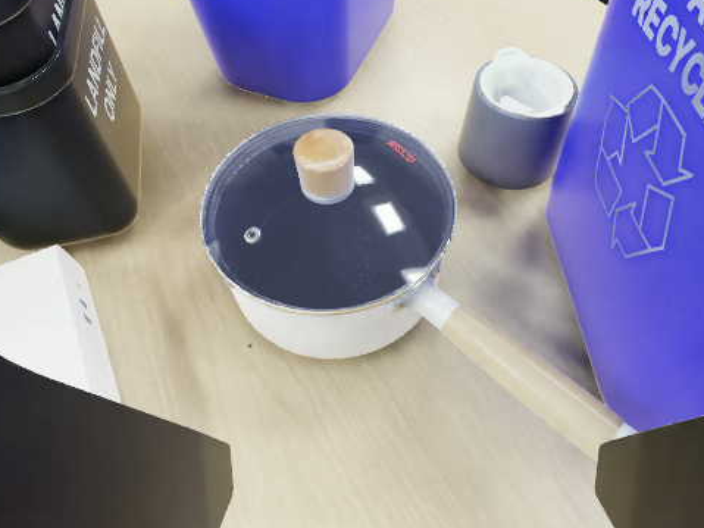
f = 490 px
Give the along-axis distance from the fingertip plane to the glass pot lid @ (374, 233). In mm, please. Format: JSON
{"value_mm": 203}
how far in front of the tool tip is the white saucepan @ (297, 336), along the approach
In mm, please. Format: JSON
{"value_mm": 206}
Would the hand remain short of the dark grey cup @ (482, 150) following a 600mm forward move along its axis? Format: JSON
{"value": false}
How far in front of the end effector tip, along its axis, is the white cup insert @ (540, 96) (mm)? Format: JSON
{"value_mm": 361}
How far apart sideways are the gripper tips and the black bin @ (66, 163), and in what direction (mm)? Format: JSON Count left as positive.
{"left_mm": 216}
